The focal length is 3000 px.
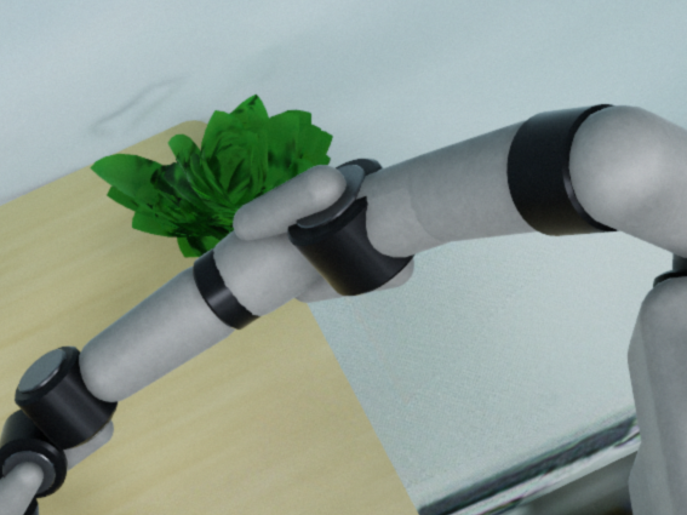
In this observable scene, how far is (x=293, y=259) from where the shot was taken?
2.255m

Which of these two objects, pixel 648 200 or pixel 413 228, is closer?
pixel 648 200

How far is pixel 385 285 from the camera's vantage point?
224.9cm

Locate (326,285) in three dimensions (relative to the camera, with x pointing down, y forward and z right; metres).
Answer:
(0.021, 2.274, -0.013)

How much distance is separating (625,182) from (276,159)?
0.624 meters

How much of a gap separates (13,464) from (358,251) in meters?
0.350

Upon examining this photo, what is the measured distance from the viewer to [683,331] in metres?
2.042

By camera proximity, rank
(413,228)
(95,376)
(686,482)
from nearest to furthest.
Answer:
(686,482), (413,228), (95,376)

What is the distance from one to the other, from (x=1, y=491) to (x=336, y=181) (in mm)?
385

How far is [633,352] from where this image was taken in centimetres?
211.4

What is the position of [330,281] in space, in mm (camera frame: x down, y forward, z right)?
(18, 2233, -10)

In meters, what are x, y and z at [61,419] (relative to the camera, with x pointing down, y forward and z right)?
(0.125, 2.321, -0.218)

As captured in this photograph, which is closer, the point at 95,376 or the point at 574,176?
the point at 574,176

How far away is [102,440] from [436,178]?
387 mm

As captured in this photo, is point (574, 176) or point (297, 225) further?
point (297, 225)

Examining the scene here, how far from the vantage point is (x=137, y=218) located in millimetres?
2518

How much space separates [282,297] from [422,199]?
0.574ft

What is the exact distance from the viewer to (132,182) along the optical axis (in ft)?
8.333

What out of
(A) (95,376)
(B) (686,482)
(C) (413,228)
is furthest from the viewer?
(A) (95,376)

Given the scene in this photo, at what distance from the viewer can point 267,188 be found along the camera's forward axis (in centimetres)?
257.4

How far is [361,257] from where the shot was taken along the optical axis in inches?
86.66

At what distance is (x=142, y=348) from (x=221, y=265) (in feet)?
0.300

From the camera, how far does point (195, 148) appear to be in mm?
2556
